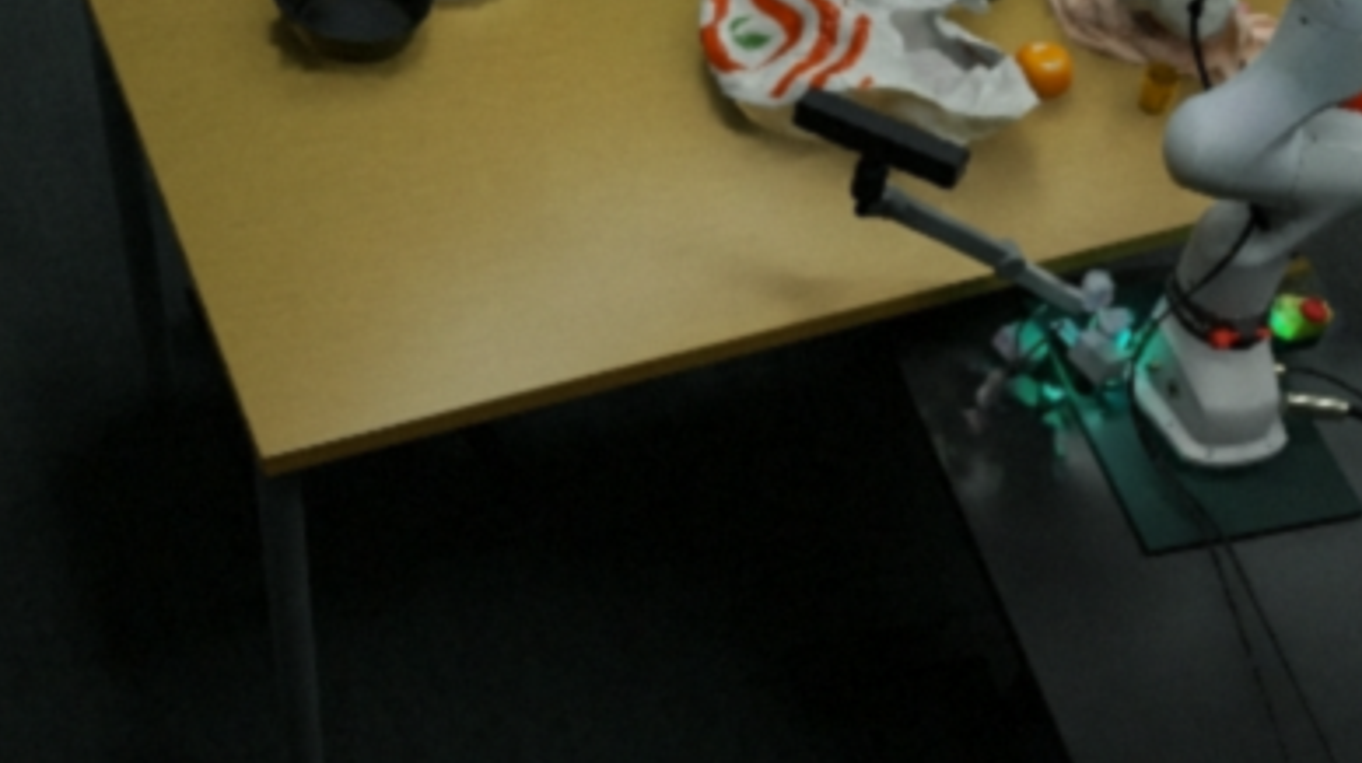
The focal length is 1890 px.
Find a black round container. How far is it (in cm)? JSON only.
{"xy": [386, 22], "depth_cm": 224.4}
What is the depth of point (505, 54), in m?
2.247
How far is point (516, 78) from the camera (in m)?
2.223
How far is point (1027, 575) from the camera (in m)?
2.050
